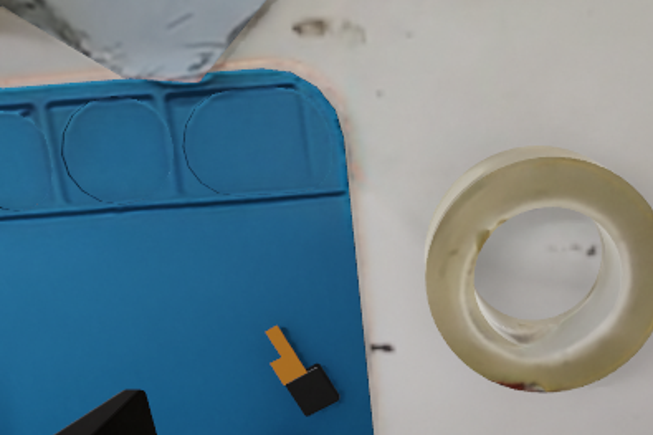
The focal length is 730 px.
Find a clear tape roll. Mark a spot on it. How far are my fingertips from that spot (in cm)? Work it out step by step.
Where the fingertips would meet: at (410, 420), depth: about 11.1 cm
Clear tape roll: at (548, 364), depth: about 19.3 cm
Ahead = object depth - fingertip depth = 19.3 - 11.1 = 8.2 cm
Right of the fingertips: about 3.5 cm
Down from the fingertips: about 0.4 cm
Distance = sqrt(ahead^2 + right^2 + down^2) = sqrt(8.2^2 + 3.5^2 + 0.4^2) = 8.9 cm
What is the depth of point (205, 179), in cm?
20.3
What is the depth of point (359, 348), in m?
0.214
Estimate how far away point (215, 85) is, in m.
0.195
